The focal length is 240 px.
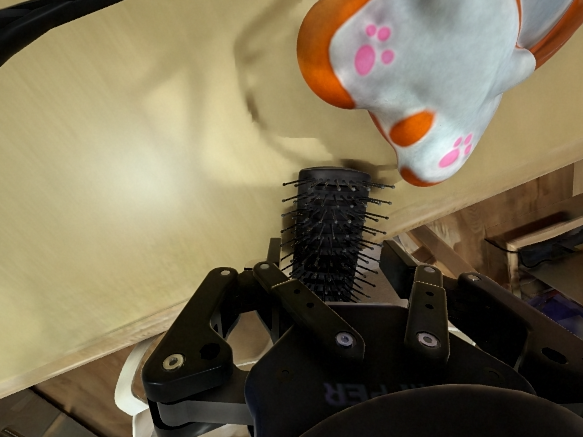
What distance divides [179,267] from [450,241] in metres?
1.20

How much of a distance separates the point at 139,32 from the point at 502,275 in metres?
1.42

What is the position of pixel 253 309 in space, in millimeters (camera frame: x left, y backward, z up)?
(19, -116, -46)

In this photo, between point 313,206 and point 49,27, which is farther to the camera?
point 313,206

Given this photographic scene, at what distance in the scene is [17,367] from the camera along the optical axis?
0.694 feet

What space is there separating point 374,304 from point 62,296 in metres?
0.23

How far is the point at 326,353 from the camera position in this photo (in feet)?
0.23

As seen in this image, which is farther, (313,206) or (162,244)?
(162,244)

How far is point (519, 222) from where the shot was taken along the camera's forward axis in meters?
0.99

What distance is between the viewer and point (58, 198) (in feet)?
0.52

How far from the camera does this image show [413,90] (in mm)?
92

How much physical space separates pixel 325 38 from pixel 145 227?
158 millimetres

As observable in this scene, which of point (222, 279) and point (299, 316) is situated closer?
point (299, 316)

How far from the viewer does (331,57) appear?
0.283ft

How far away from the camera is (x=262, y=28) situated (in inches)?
5.04

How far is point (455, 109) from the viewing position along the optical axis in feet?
0.30

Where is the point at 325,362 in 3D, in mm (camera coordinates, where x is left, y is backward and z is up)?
(-10, -70, -44)
